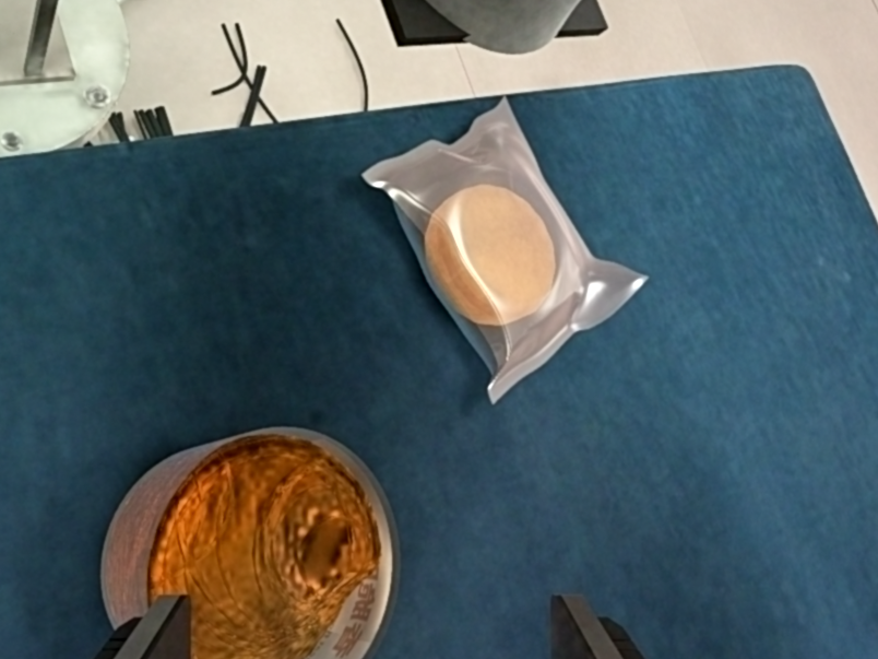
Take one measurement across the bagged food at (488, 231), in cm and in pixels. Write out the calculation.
Real size ≈ 12.3 cm
Edge pixels: (423, 144), (568, 338)
Size in pixels = √((568 − 423)² + (338 − 144)²) = 242 px
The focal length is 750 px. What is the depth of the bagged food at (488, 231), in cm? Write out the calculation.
Distance = focal length × real size / size in pixels = 750 × 12.3 / 242 = 38.1 cm
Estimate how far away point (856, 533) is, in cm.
47.5
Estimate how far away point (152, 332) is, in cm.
29.8
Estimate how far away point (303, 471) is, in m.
0.241
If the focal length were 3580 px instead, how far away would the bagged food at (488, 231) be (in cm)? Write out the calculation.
Distance = focal length × real size / size in pixels = 3580 × 12.3 / 242 = 182.0 cm
